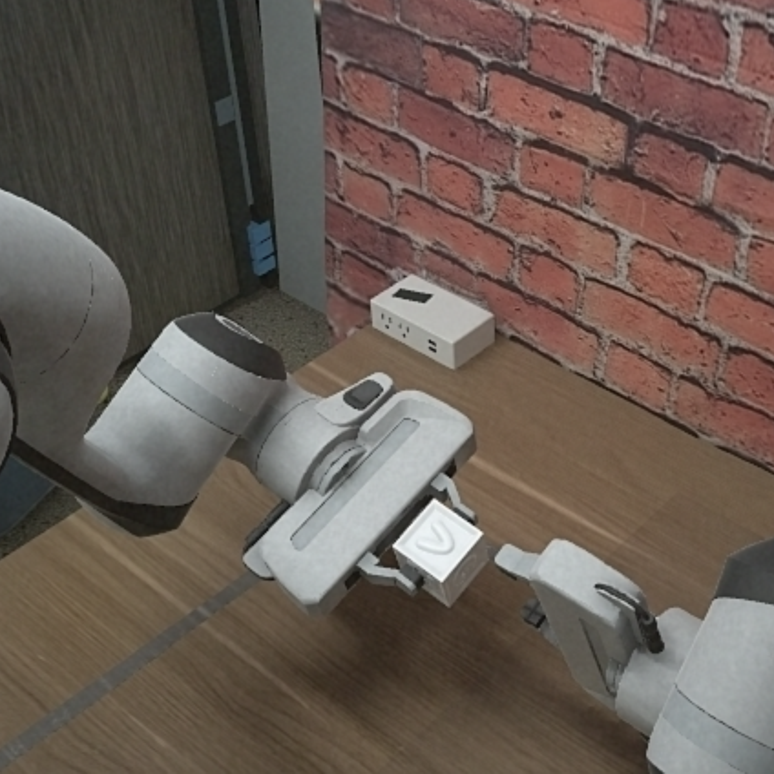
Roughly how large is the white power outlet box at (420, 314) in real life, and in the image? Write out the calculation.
True span ≈ 14.7 cm
Edges: (381, 293), (484, 348)
Span in pixels = √((484 − 381)² + (348 − 293)²) = 117 px
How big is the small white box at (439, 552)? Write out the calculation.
True span ≈ 5.3 cm
Edges: (422, 574), (467, 521)
Span in pixels = √((467 − 422)² + (574 − 521)²) = 70 px
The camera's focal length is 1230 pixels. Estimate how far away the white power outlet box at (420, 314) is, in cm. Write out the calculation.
Distance = focal length × true span ÷ span in pixels = 1230 × 14.7 ÷ 117 = 154.5 cm
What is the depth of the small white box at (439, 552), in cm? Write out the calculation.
Distance = focal length × true span ÷ span in pixels = 1230 × 5.3 ÷ 70 = 93.1 cm
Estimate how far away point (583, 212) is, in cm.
134.2
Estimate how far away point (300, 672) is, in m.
1.123
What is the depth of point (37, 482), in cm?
249.8
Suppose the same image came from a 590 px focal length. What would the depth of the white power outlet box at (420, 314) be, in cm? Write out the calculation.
Distance = focal length × true span ÷ span in pixels = 590 × 14.7 ÷ 117 = 74.1 cm
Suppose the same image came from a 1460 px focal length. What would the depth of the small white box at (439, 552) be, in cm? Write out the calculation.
Distance = focal length × true span ÷ span in pixels = 1460 × 5.3 ÷ 70 = 110.5 cm
